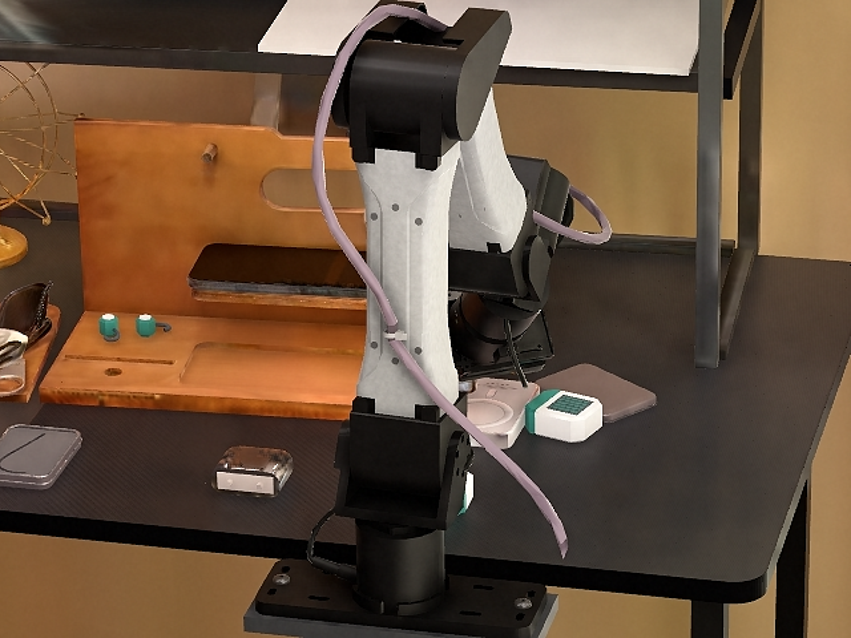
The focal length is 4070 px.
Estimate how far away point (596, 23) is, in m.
3.293
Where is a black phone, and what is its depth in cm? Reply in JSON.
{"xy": [262, 266], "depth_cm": 327.5}
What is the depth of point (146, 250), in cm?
333.7
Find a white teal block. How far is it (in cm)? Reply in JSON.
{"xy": [573, 408], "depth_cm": 315.4}
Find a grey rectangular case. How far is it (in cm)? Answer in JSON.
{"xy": [39, 467], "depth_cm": 311.4}
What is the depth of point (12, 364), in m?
3.283
